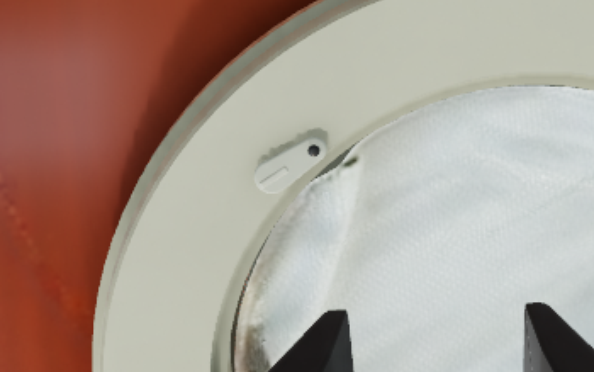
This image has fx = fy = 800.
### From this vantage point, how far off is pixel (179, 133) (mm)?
213

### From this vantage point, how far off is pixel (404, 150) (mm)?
218

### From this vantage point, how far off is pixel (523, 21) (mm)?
196

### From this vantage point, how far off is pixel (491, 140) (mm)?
218

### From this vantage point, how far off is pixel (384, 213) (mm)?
226

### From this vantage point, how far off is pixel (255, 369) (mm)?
237

